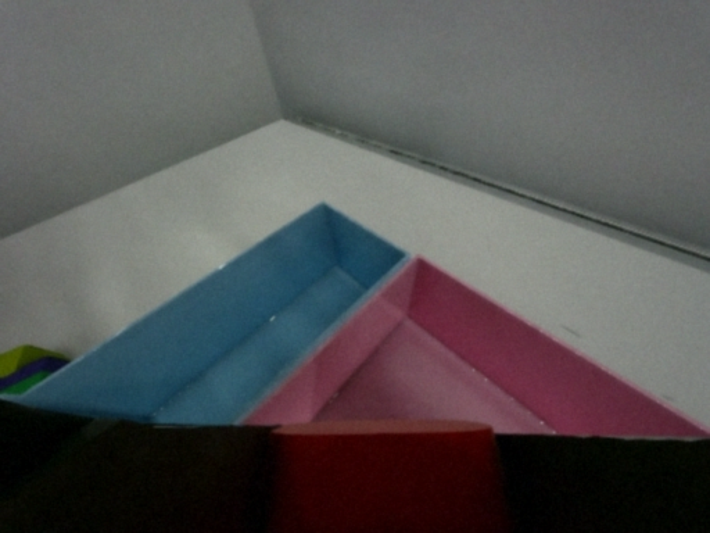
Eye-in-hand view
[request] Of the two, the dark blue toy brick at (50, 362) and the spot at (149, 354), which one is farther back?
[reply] The dark blue toy brick at (50, 362).
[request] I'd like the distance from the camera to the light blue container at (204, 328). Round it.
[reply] About 14 centimetres.
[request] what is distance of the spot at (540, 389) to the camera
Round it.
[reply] About 11 centimetres.
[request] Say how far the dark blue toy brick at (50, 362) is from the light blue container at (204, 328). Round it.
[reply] About 11 centimetres.
